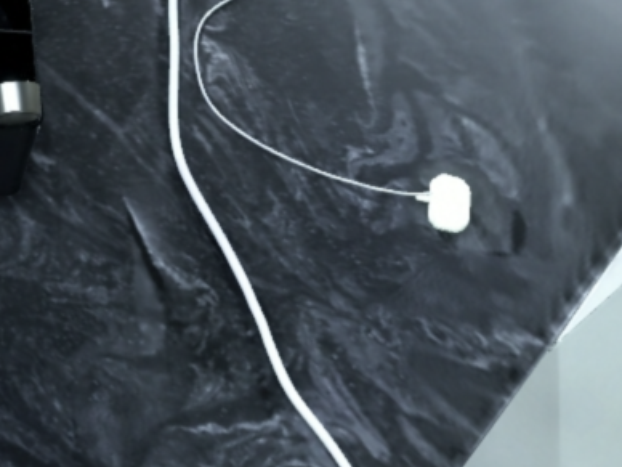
What's the camera depth reading for the white power cable at pixel 228,254 in meters? Roughly is fine. Answer in JSON.
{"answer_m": 1.16}
How much extra distance from the camera does the small white charging case at pixel 448,193 have compared with the short metal cylinder at pixel 26,106 in meters? Roughly is fine. Answer in JSON.
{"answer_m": 0.23}
Along the viewing direction, how far away is point 74,438 in meters? Roughly is fine. Answer in JSON.
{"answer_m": 1.05}
Looking at this photo, what's the depth of point 440,299 in meters? Roughly is fine. Answer in JSON.
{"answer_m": 1.21}
How far away does point 348,345 sit from the point where this was shot in meters? Roughly is fine. Answer in JSON.
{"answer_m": 1.16}
Point 40,376 is it farther from camera than point 497,34? Answer in JSON.
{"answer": false}
How far is it from the short metal cylinder at pixel 26,106 over to the small white charging case at pixel 448,193 in meters? Roughly is fine. Answer in JSON.
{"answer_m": 0.42}
Say which is more distant from the camera: point 571,52 or point 76,236. Answer in JSON.
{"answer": "point 571,52"}
